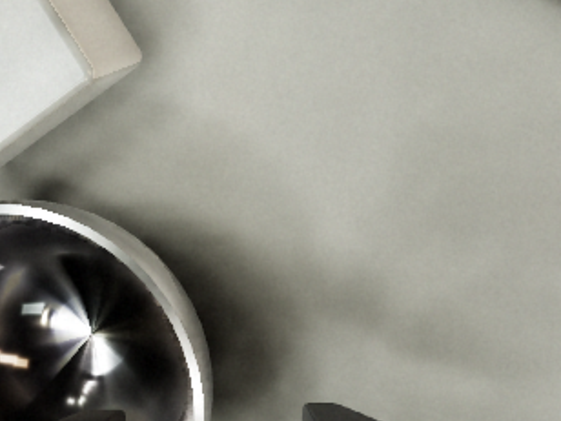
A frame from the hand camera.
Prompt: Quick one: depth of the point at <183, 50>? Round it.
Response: Estimated at 20 cm.

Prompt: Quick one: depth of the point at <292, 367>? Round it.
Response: Estimated at 21 cm.

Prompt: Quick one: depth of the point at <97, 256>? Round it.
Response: Estimated at 21 cm.

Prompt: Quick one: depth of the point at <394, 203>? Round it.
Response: Estimated at 20 cm.

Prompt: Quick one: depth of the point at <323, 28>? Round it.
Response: Estimated at 20 cm.

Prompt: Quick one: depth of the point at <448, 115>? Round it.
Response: Estimated at 19 cm.

